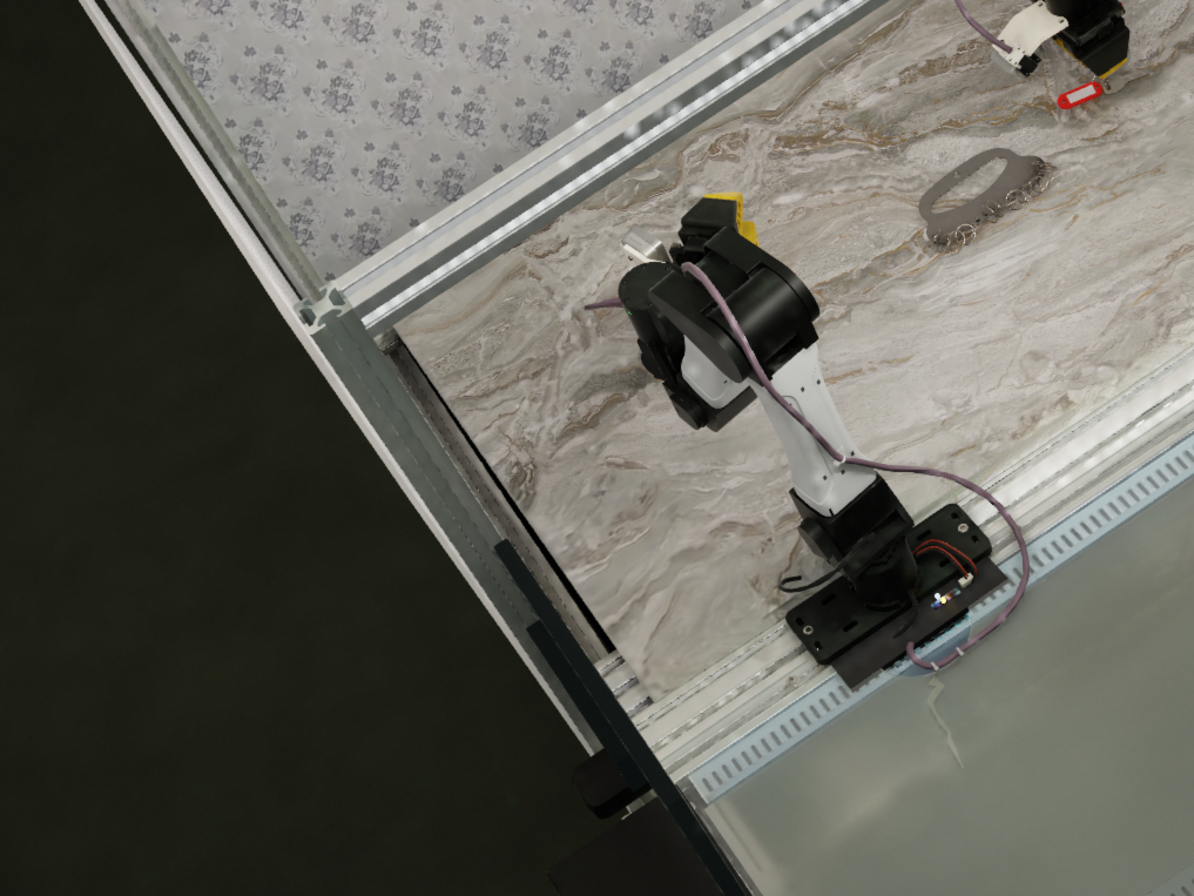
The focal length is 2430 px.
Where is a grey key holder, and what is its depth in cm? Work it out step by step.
Pixel: (964, 217)
Edge pixels: (926, 231), (1033, 156)
Size in the image = √((1033 - 926)² + (231 - 156)²) = 131 px
Physical size ≈ 14.0 cm
Depth = focal length × physical size / size in the image = 2430 × 14.0 / 131 = 259.7 cm
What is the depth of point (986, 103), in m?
2.628
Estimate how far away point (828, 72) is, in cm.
273.3
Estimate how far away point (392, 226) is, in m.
2.776
